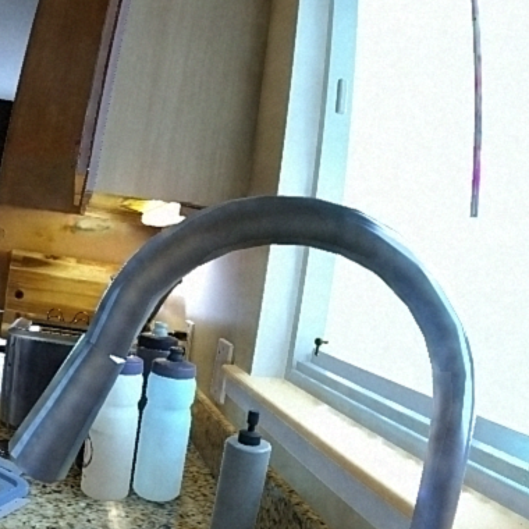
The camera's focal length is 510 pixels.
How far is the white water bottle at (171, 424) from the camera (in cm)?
74.4
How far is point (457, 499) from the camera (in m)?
0.234
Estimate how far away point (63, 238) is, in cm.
176.0
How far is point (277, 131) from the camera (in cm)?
85.6
